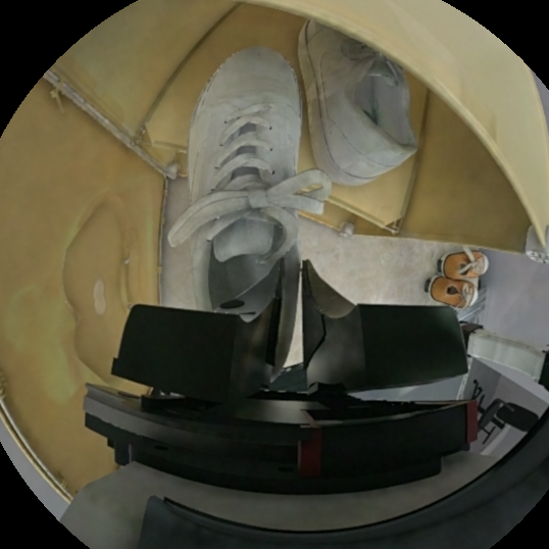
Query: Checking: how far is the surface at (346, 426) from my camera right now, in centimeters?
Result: Approximately 2.5 cm.
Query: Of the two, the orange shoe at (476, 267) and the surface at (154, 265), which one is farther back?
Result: My answer is the orange shoe at (476, 267).
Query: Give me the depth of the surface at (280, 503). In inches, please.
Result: Depth: 0.6 in.
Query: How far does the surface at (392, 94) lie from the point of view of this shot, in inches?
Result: 6.3 in or so.
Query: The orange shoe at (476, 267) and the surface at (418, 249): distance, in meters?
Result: ~0.207 m
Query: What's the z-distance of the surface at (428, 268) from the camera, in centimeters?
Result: Roughly 47.0 cm from the viewpoint.
